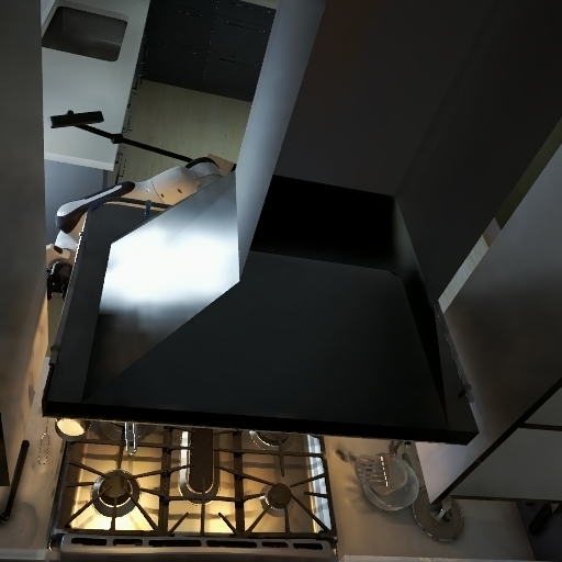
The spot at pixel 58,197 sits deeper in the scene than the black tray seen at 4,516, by 1.26 m.
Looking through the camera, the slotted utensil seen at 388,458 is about 1.38 m away.
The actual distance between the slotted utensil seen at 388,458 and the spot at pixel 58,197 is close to 2.04 m.
